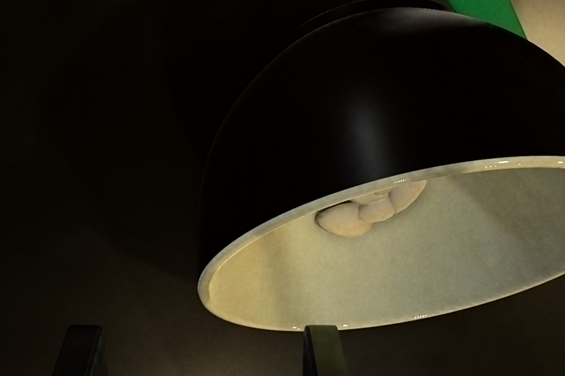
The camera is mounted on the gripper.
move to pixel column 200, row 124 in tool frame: 0.4 centimetres left, 1.8 centimetres up, 9.8 centimetres forward
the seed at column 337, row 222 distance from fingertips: 9.4 centimetres
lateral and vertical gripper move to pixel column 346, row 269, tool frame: 4.2 centimetres right, 2.5 centimetres down
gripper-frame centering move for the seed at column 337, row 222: 3.9 centimetres right, 1.0 centimetres down
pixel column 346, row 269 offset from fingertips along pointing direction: 8.0 centimetres
